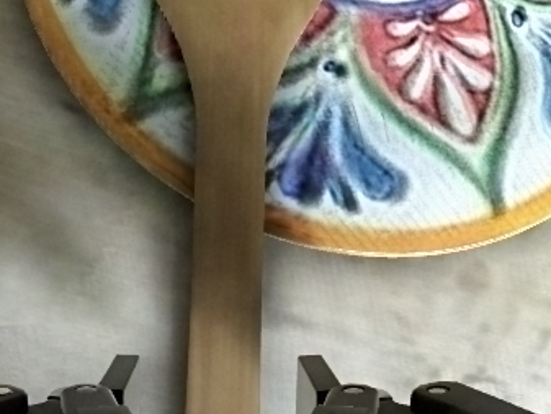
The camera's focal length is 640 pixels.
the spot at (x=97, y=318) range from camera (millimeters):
212
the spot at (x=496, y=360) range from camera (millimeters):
225
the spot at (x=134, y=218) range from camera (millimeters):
212
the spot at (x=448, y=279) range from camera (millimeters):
223
